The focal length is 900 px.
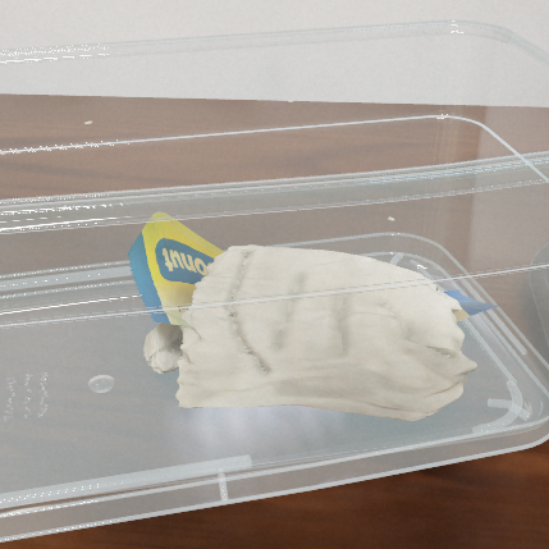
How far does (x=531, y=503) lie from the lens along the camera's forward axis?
0.881ft

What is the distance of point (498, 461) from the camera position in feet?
0.937

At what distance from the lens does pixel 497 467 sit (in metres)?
0.283

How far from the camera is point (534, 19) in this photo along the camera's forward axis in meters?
0.553

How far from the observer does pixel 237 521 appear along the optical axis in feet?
0.863
